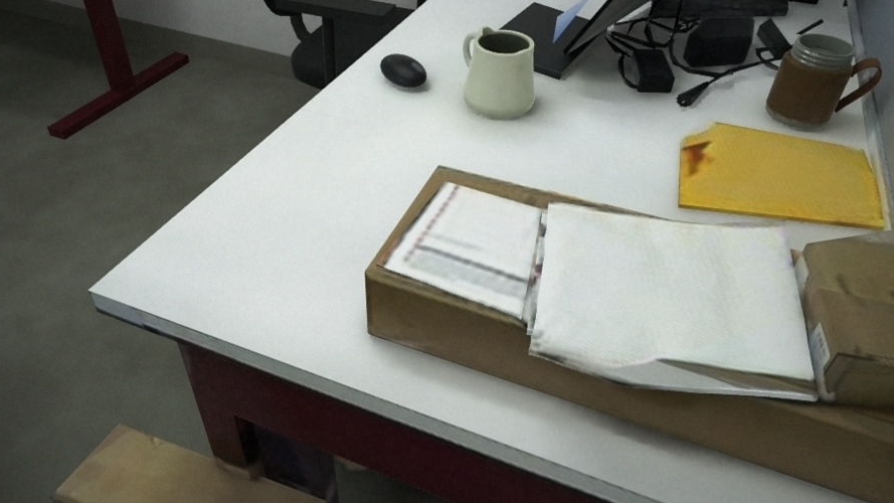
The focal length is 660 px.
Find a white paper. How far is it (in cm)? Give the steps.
Location: (492, 230)
Edges: (412, 220), (530, 264)
Apparent size = √((530 - 412)² + (264 - 220)²) = 126 px
Actual size ≈ 11.8 cm
Depth = focal length × actual size / apparent size = 660 × 11.8 / 126 = 61.8 cm
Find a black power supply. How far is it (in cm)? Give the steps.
Location: (721, 46)
Edges: (686, 43), (752, 43)
Apparent size = 752 - 686 = 66 px
Actual size ≈ 10.0 cm
Depth = focal length × actual size / apparent size = 660 × 10.0 / 66 = 100.0 cm
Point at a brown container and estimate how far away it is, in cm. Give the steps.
Location: (814, 86)
Edges: (780, 63), (851, 103)
Apparent size = √((851 - 780)² + (103 - 63)²) = 81 px
Actual size ≈ 10.7 cm
Depth = focal length × actual size / apparent size = 660 × 10.7 / 81 = 87.2 cm
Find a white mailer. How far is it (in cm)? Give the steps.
Location: (651, 330)
Edges: (539, 289), (802, 312)
Apparent size = √((802 - 539)² + (312 - 289)²) = 264 px
Actual size ≈ 20.7 cm
Depth = focal length × actual size / apparent size = 660 × 20.7 / 264 = 51.8 cm
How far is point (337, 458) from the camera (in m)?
1.338
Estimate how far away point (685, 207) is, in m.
0.774
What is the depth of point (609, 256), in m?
0.569
